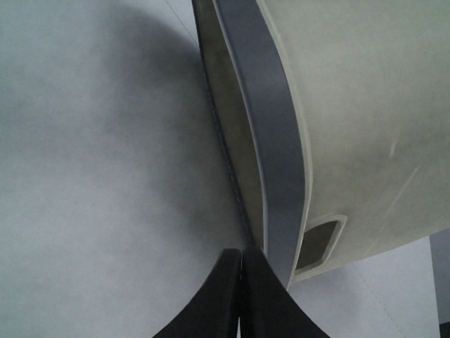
Determine whether the spot at pixel [294, 215] or the spot at pixel [174, 115] is closer to the gripper's fingertip.
spot at pixel [294, 215]
How far past the fingertips, in the pointing direction, is the spot at pixel [157, 247]? Give it in mm. Number only.
125
How far does the spot at pixel [157, 247] sit to either side of the jaws? Give it in mm.
62 left
